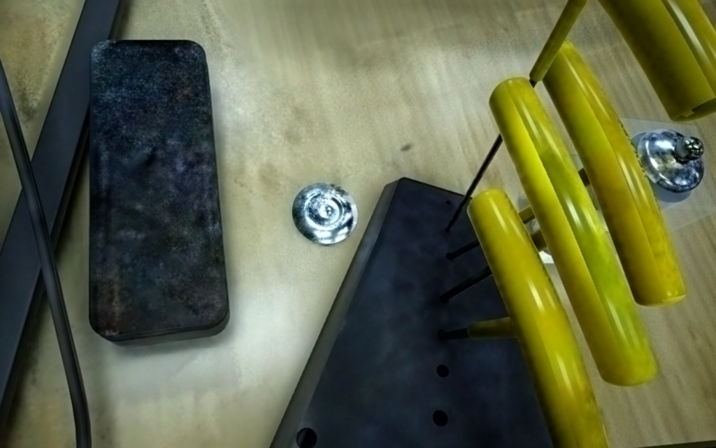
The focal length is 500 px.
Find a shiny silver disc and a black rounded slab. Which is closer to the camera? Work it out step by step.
Shiny silver disc: at (313, 211), depth ≈ 23.5 cm
Black rounded slab: at (166, 170), depth ≈ 19.9 cm
Depths: 19.9 < 23.5
Answer: black rounded slab
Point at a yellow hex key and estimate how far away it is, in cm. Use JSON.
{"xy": [553, 350], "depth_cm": 11.5}
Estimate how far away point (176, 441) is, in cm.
19.3
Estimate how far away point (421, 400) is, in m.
0.19
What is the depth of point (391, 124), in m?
0.26
